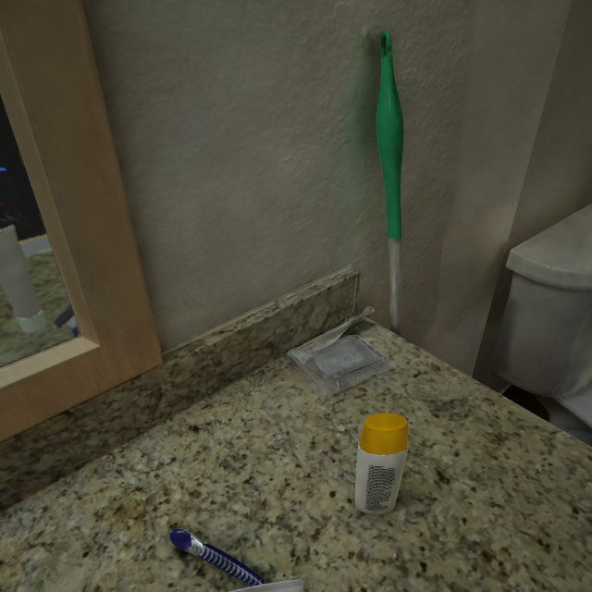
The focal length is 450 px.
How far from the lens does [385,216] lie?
678 mm

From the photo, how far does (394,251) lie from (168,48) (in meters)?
0.367

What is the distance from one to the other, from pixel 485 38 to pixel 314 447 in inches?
24.76

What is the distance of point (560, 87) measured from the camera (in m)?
0.887

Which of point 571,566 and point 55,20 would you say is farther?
point 571,566

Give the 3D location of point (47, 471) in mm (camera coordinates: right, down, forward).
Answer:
(-246, 173, 442)

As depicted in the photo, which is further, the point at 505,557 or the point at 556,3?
the point at 556,3

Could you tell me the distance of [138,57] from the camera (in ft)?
1.197

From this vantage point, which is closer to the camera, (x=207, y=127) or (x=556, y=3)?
(x=207, y=127)

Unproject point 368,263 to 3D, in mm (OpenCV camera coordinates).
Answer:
(113, -51, 698)

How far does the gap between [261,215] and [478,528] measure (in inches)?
15.13

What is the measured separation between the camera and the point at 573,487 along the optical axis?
440mm

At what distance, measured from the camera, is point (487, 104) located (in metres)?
0.736

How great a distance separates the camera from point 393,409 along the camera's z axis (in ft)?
1.738

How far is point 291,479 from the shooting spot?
17.81 inches

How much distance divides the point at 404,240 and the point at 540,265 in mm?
361

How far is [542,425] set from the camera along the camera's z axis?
506 millimetres
